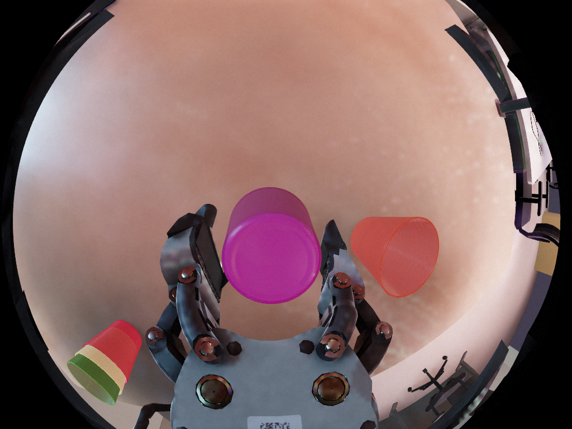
What's the z-distance of the purple plastic cup at pixel <260, 240> from the camera? I need it in inches. Use a full sentence.
The purple plastic cup at pixel <260, 240> is at a depth of 4.0 inches.
What's the distance to the pinkish-red plastic cup at pixel <124, 344> from the camera position? I need it in inches. Use a full sentence.
In this image, the depth of the pinkish-red plastic cup at pixel <124, 344> is roughly 6.3 inches.
Find the depth of the spot at <363, 123>. I need it in inches. Use a full sentence.
The z-distance from the camera to the spot at <363, 123> is 8.3 inches.
Next: depth of the orange-red plastic cup at pixel <385, 253> minus depth of the spot at <174, 311>. I need it in inches. Use a full sentence.
How much farther the orange-red plastic cup at pixel <385, 253> is than the spot at <174, 311> from the camera: 5.9 inches.
Compute the depth of the spot at <386, 303> in camera coordinates. I need it in inches. Use a full sentence.
From where the picture was taken, the spot at <386, 303> is about 9.9 inches away.
Give me the range from the camera to the spot at <353, 52>. I need it in inches. Use a full sentence.
In camera coordinates, the spot at <353, 52> has a depth of 7.7 inches.
